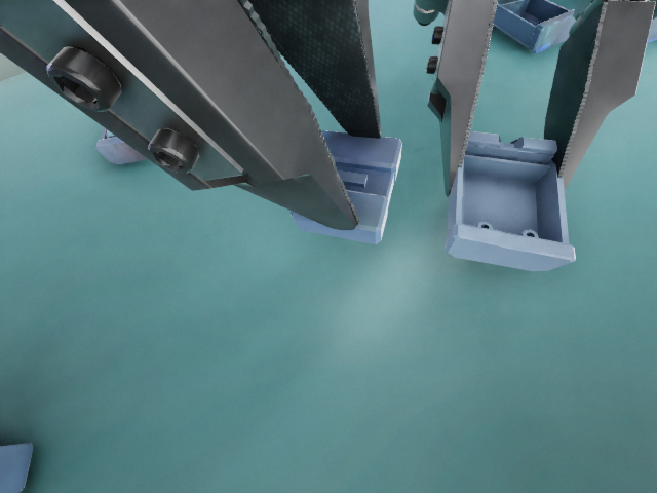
[request] Check whether the distance from the camera to the point at <17, 320> is below 0.049 metres.
A: No B: Yes
[reply] A: No
[request] How far off is the point at <427, 393> from whoever took this picture?
A: 0.165 metres B: 0.091 metres
[reply] B: 0.091 metres
[request] Say how much deeper the point at <247, 213> sits than the point at <351, 188>.
A: 0.086 metres B: 0.049 metres
[reply] B: 0.049 metres
[request] Determine whether the point at <584, 328> is positioned at a distance of less than 0.05 metres from the camera.
A: Yes B: No
[reply] B: No
[request] Along the viewing direction, how far away is the point at <645, 372>?
A: 0.053 metres B: 0.155 metres C: 0.091 metres D: 0.267 metres
[reply] C: 0.091 metres
[request] Estimate the real-world distance between the point at <554, 277> and the point at <351, 188>.
A: 0.033 metres B: 0.052 metres C: 0.084 metres
[reply] C: 0.084 metres
[request] How far would I have to move to get from the point at <247, 213> to the point at <584, 328> in a straight line?
A: 0.070 metres B: 0.130 metres C: 0.241 metres
[reply] B: 0.130 metres
[request] Estimate depth: the point at <554, 277>.
A: 0.023 metres B: 0.050 metres C: 0.107 metres D: 0.011 metres
[reply] C: 0.107 metres
